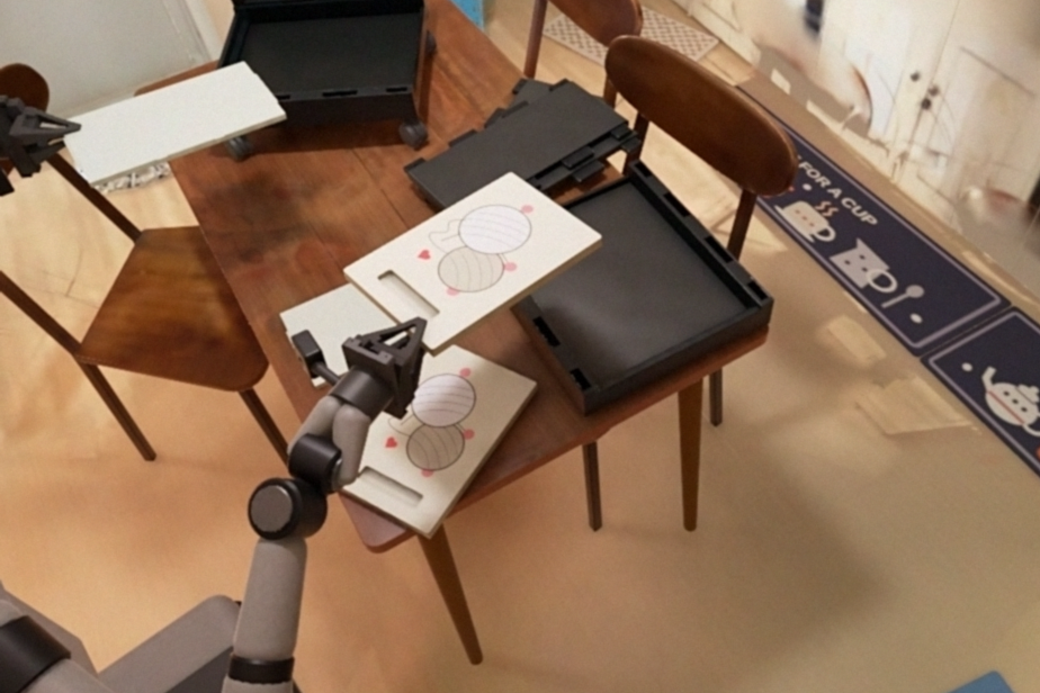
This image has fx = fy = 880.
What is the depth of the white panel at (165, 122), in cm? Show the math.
Physical span ≈ 29.0 cm
Opposite edges: (72, 156), (265, 87)
Span in pixels = √((265 − 72)² + (156 − 87)²) = 205 px
Distance from the camera = focal length × physical span / span in pixels = 880 × 29.0 / 205 = 124.5 cm
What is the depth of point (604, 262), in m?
1.392
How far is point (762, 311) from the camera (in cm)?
129.8
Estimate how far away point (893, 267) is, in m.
2.358
